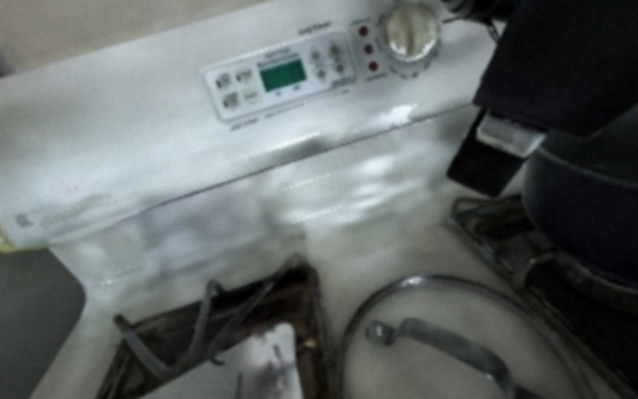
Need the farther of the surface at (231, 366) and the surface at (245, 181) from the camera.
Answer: the surface at (245, 181)
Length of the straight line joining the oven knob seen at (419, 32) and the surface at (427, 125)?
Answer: 138 millimetres
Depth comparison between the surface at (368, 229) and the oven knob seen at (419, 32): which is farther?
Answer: the surface at (368, 229)
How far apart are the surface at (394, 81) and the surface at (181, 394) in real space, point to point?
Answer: 324 millimetres
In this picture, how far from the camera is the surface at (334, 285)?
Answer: 303 millimetres
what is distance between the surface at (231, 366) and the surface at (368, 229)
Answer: 207 millimetres
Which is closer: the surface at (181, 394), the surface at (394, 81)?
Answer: the surface at (181, 394)
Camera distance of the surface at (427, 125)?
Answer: 352 millimetres
